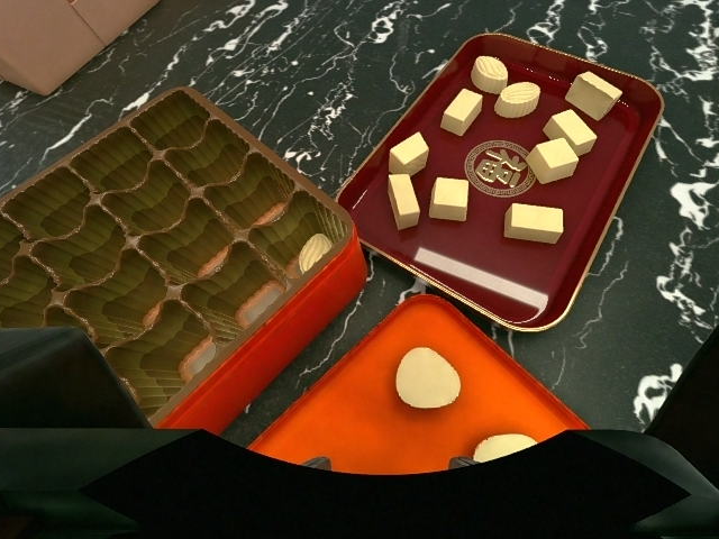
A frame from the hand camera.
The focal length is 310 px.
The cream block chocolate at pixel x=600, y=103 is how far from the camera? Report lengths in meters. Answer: I'd say 0.235 meters.
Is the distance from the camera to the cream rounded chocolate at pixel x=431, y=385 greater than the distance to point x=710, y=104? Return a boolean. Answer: False
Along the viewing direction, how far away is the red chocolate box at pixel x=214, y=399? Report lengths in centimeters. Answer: Somewhere near 16.2 centimeters.
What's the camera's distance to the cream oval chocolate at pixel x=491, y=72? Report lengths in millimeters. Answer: About 259 millimeters.
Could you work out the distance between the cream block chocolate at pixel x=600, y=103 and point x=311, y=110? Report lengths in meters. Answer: Straight line: 0.243 meters.
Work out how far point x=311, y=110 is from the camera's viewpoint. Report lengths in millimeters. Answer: Roughly 294 millimeters.
